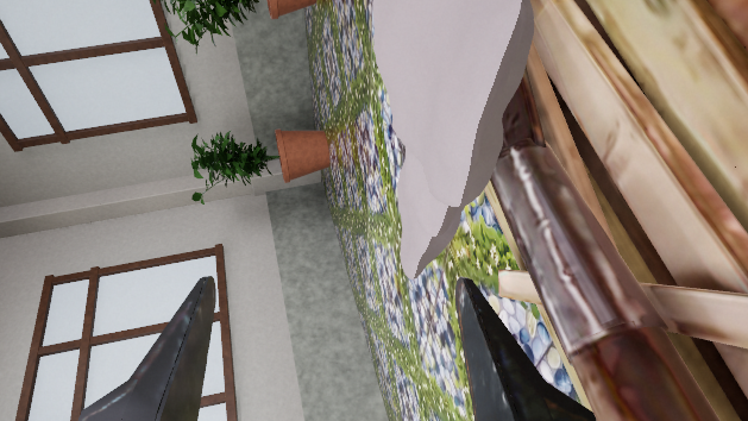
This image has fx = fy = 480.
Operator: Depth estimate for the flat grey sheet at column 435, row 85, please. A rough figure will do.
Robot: around 19 cm
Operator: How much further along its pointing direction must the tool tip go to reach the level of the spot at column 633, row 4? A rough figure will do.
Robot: around 13 cm
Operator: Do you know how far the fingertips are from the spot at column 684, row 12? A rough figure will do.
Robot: around 16 cm
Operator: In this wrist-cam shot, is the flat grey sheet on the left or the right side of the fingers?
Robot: right
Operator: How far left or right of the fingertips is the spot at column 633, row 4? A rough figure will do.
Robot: 12 cm right
